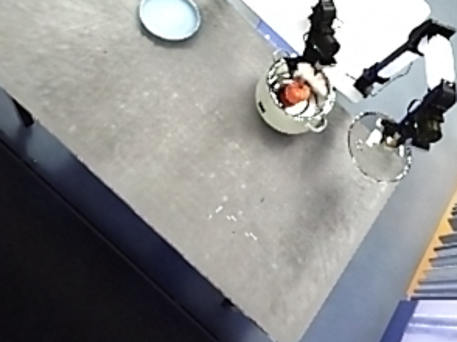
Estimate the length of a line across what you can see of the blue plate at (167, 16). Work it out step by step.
Actual size ≈ 19.6 cm
Edge pixels: (140, 15), (198, 15)
Apparent size = 198 − 140 = 58 px
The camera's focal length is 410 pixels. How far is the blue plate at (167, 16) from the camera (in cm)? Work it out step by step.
Depth = focal length × actual size / apparent size = 410 × 19.6 / 58 = 138.6 cm
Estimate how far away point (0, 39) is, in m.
1.18
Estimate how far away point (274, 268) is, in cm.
120.8
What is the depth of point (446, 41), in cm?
115.2
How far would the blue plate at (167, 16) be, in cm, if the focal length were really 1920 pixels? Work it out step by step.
Depth = focal length × actual size / apparent size = 1920 × 19.6 / 58 = 648.8 cm
